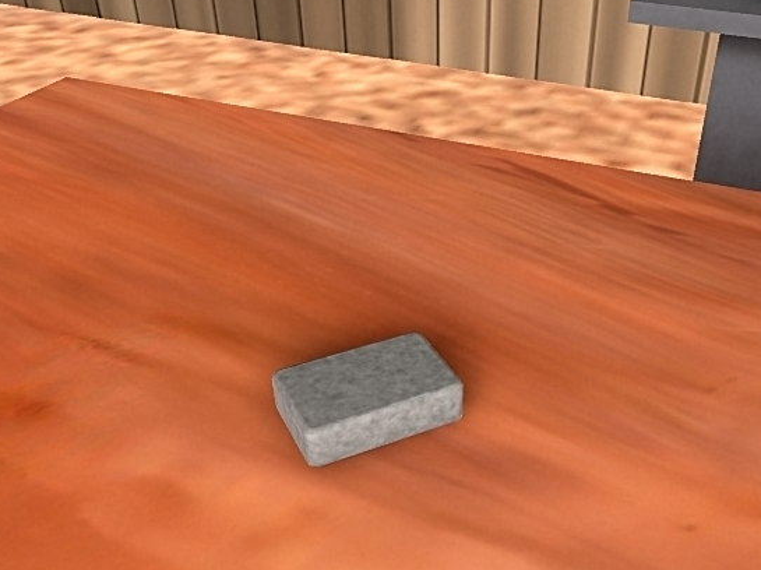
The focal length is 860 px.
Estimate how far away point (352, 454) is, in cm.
20.8
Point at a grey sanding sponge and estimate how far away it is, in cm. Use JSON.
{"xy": [326, 389], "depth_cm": 21.1}
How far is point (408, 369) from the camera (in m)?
0.22
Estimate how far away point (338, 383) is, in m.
0.21
